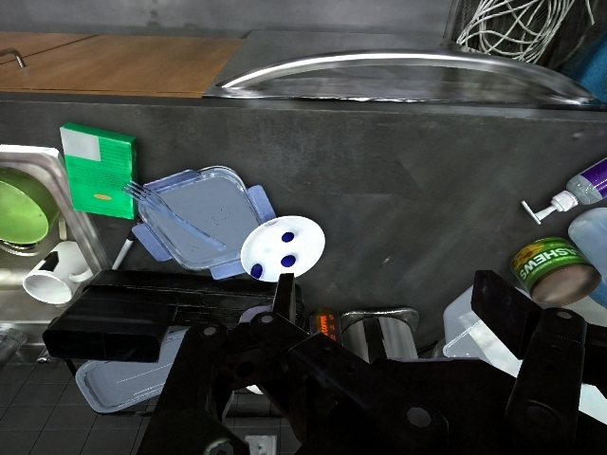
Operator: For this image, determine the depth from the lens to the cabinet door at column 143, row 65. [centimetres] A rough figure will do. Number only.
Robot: 69
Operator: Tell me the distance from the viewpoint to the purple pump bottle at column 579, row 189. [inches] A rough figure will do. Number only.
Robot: 18
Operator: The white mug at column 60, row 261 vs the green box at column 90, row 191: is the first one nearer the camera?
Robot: No.
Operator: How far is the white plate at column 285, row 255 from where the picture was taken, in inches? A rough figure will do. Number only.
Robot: 22
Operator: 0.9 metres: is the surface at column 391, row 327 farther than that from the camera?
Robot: No.
